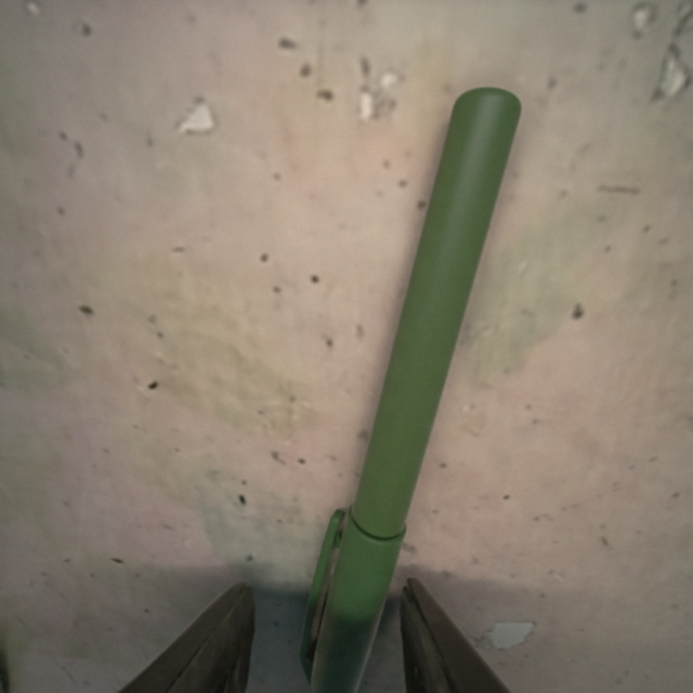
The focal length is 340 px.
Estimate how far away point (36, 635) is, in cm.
10.5
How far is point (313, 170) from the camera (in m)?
0.061
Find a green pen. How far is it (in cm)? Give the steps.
Pixel: (440, 251)
Endpoints: (369, 532), (493, 87)
Apparent span = √((493 - 369)² + (532 - 87)²) = 462 px
Real span ≈ 7.8 cm
Depth = focal length × real span / apparent span = 340 × 7.8 / 462 = 5.7 cm
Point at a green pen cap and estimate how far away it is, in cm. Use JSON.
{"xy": [354, 614], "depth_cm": 7.4}
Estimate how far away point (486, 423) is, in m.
0.072
